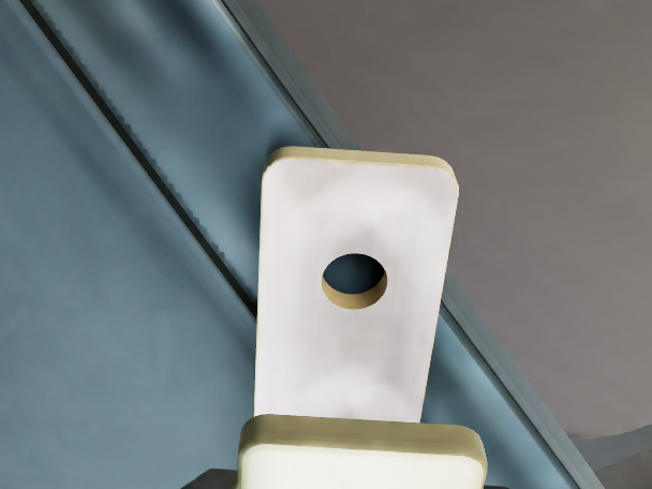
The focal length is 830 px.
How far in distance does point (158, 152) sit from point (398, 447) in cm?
6.2

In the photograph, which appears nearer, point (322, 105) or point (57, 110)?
point (57, 110)

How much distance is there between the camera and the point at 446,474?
9.7 cm

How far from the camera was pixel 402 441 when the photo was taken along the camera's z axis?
97 mm

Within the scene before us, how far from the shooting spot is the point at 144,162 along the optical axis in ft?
0.424

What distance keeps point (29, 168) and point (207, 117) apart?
0.099 feet

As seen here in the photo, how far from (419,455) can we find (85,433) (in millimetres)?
84

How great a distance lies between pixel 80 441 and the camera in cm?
15.8

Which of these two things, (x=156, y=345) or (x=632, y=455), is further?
(x=632, y=455)

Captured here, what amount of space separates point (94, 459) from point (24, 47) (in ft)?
0.270

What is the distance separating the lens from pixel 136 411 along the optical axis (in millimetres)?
154

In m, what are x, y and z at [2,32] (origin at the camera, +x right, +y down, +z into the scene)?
(-0.047, -0.031, 0.118)

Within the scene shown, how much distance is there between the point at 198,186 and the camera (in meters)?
0.133

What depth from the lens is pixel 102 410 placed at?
15.4cm

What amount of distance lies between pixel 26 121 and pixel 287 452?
0.067m

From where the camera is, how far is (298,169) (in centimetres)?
12.5

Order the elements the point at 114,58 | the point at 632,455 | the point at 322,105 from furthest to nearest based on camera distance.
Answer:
the point at 632,455 > the point at 322,105 > the point at 114,58

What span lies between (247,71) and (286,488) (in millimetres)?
61

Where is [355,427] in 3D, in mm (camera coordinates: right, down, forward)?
(3, 22, 98)

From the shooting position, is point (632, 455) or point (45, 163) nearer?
point (45, 163)

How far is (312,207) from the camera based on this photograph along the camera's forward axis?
12.8cm

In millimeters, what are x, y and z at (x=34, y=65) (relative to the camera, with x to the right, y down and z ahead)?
(-43, -26, 120)

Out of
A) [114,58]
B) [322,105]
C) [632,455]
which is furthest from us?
[632,455]
